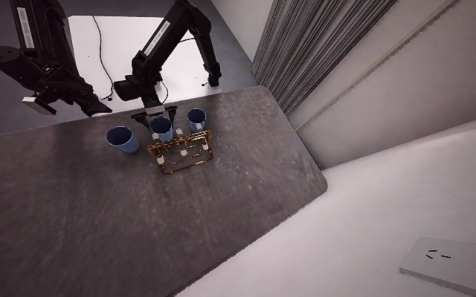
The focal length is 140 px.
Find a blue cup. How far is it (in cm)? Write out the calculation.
Position in the image: (130, 145)
Edges: (119, 148), (128, 127)
Span in pixels = sqrt((128 - 119)^2 + (148 - 127)^2) = 23 px
True span: about 8.6 cm
Depth = focal length * true span / span in pixels = 140 * 8.6 / 23 = 52.3 cm
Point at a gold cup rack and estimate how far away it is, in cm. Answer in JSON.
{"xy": [155, 136], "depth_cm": 52.8}
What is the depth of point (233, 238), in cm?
58.0
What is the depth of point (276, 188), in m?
0.71
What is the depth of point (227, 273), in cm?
45.8
